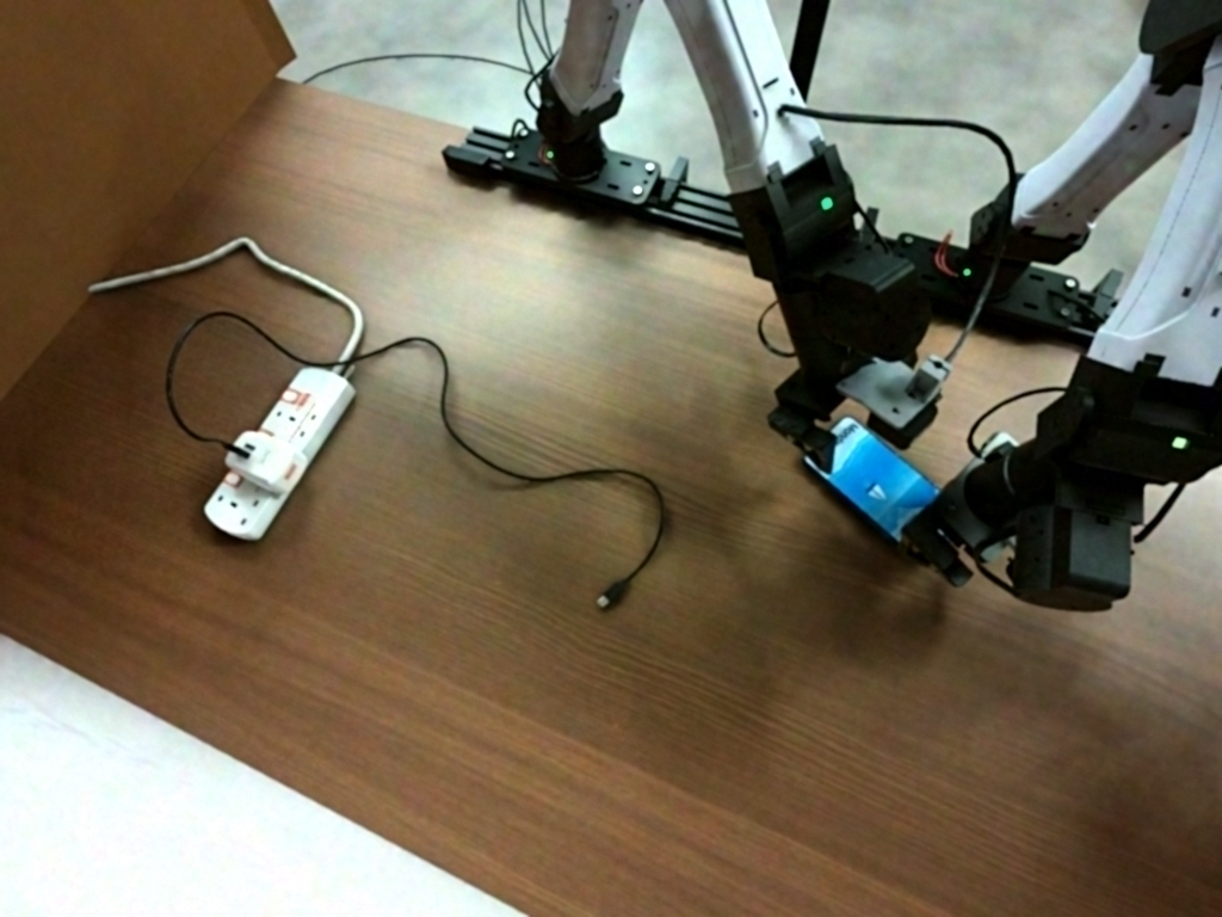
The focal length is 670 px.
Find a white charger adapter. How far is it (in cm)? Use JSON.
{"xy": [275, 475], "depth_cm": 68.7}
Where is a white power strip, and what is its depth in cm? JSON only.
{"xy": [298, 411], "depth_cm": 75.2}
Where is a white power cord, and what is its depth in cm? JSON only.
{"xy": [323, 289], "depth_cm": 83.5}
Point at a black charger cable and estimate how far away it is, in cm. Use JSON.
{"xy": [500, 469], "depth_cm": 71.8}
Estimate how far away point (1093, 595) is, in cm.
42.4
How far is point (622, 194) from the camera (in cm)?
82.6
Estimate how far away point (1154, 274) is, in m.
0.385
